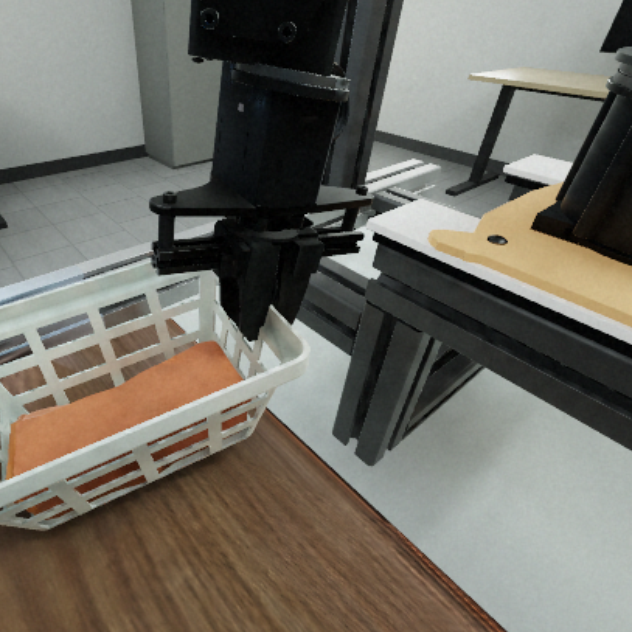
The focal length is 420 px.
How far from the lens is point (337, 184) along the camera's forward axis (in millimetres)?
401

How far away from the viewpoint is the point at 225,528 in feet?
0.616

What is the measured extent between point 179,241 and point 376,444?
22.1 centimetres

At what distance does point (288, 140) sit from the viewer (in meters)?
0.144

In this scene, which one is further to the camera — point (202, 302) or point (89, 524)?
point (202, 302)

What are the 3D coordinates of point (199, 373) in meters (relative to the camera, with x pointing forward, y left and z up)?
(0.182, 0.056, -0.026)

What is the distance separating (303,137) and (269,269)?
0.165 feet

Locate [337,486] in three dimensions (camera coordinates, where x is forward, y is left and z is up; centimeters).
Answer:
(21.7, -0.5, -8.5)

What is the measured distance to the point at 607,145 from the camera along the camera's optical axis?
0.219 m

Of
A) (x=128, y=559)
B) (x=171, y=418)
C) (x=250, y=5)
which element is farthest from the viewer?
(x=128, y=559)

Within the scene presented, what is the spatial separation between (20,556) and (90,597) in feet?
0.121

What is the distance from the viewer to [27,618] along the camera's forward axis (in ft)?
0.469

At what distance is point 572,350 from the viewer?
0.206 m

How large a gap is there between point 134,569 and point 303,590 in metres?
0.071

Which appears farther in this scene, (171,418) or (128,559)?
(128,559)

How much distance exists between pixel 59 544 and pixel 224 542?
7.2 cm

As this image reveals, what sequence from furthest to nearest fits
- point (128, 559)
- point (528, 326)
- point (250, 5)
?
1. point (528, 326)
2. point (128, 559)
3. point (250, 5)

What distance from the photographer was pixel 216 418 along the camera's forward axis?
0.166 meters

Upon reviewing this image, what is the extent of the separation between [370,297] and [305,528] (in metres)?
0.134

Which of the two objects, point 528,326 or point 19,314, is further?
point 528,326

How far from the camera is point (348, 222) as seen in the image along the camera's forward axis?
0.653 ft

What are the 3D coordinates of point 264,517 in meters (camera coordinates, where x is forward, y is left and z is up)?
(0.196, 0.028, -0.094)

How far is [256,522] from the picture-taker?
0.194m
